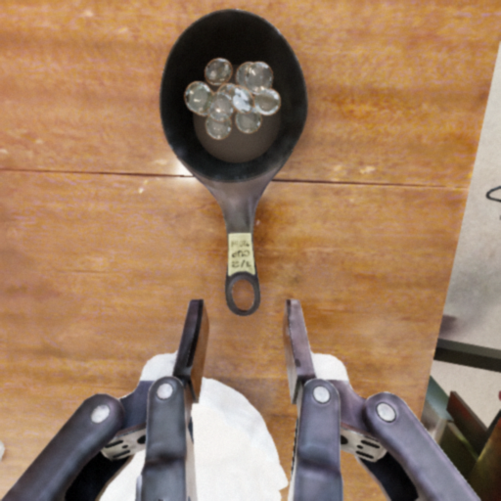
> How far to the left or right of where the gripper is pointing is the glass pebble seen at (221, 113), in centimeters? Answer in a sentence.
The left-right offset of the glass pebble seen at (221, 113) with respect to the end effector is 1.6 cm to the left.
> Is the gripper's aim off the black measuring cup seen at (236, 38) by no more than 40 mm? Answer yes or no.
No
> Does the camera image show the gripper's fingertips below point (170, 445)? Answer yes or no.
No.
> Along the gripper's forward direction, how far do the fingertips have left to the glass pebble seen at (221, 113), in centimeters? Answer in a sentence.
The approach depth from the fingertips to the glass pebble seen at (221, 113) is about 10.4 cm.
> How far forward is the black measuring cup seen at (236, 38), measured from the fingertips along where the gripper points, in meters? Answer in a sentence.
Moving straight along its axis, the tool tip reaches the level of the black measuring cup seen at (236, 38) after 0.112 m.
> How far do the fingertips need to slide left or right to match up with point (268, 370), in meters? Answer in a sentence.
The left/right displacement of point (268, 370) relative to the tool tip is 0.017 m to the right.
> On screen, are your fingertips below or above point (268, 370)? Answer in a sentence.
In the image, the fingertips are above point (268, 370).
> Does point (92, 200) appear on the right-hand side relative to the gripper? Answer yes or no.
No
